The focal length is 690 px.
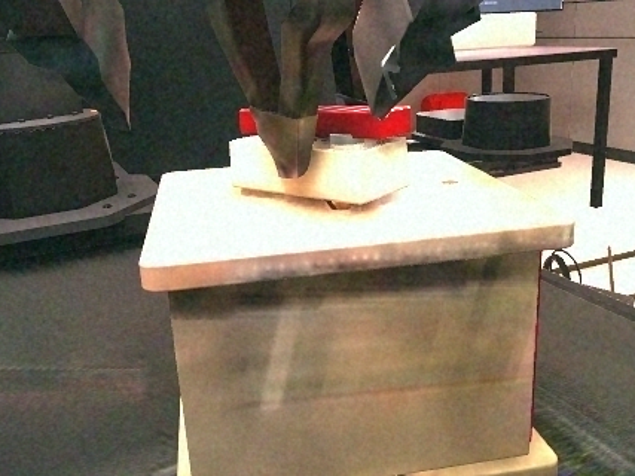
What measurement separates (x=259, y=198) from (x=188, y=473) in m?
0.114

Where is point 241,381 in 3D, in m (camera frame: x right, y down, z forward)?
(-0.026, 0.050, 0.242)

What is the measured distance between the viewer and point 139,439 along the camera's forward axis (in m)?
0.321

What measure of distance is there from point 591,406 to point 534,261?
0.389ft

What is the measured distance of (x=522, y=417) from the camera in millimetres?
267

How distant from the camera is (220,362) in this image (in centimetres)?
23.8

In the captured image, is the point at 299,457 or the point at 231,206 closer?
the point at 299,457

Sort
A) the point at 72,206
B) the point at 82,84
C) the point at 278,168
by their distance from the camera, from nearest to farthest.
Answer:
1. the point at 82,84
2. the point at 278,168
3. the point at 72,206

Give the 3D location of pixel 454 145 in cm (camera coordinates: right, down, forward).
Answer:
(16.8, -11.4, 85.2)

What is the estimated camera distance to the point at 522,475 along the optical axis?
26.6cm

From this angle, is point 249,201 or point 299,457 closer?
point 299,457

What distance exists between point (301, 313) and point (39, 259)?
0.421 meters

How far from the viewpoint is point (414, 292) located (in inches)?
9.55

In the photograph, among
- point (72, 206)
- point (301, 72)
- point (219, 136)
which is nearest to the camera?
point (301, 72)

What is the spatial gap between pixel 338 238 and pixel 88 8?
5.36 inches

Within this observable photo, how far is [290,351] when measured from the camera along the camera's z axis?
24.1cm

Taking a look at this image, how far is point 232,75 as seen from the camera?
33.53 inches

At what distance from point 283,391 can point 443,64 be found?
0.153 metres

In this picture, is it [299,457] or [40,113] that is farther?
[40,113]

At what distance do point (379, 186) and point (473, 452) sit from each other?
109mm

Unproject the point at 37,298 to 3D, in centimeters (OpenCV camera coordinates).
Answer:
(-20.0, 4.3, 50.0)

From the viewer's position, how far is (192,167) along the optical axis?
0.878m

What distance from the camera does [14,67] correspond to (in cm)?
58.8
